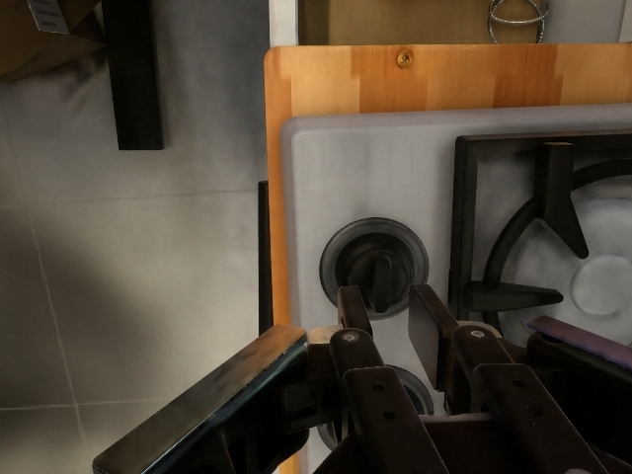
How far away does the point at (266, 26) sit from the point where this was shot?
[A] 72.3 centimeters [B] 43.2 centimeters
A
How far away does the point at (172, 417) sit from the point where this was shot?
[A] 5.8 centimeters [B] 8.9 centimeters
B
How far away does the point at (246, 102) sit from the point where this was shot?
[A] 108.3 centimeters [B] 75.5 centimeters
B
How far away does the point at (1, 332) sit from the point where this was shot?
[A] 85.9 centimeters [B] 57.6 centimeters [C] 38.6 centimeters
A
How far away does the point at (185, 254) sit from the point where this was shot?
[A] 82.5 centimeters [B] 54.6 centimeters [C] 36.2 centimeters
A
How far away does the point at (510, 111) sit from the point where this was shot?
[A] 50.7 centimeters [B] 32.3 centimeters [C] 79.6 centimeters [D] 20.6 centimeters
D
